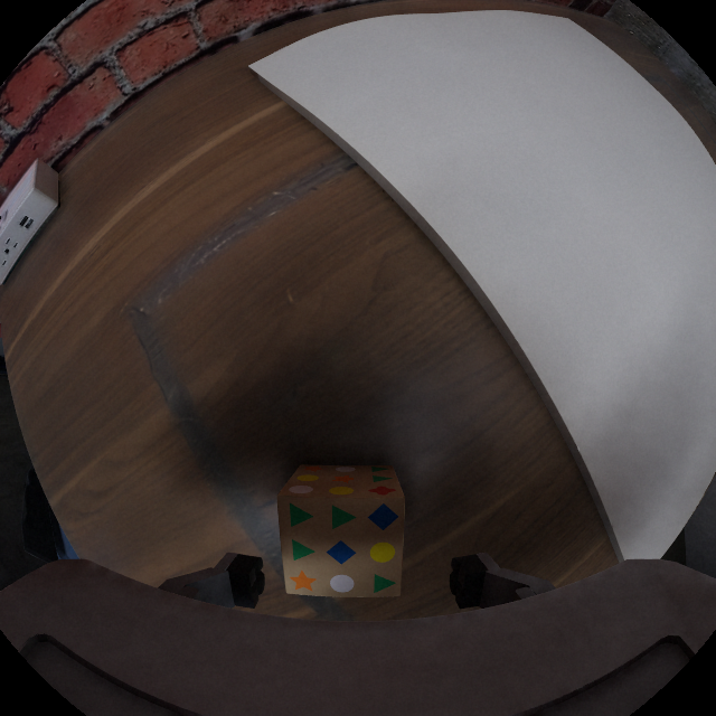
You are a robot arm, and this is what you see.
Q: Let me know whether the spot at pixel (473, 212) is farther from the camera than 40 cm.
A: no
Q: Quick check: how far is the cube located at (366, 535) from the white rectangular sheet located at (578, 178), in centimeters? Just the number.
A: 28.8
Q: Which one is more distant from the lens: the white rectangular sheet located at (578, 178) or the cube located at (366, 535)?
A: white rectangular sheet
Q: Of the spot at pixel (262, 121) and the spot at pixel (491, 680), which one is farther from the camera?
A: spot at pixel (262, 121)
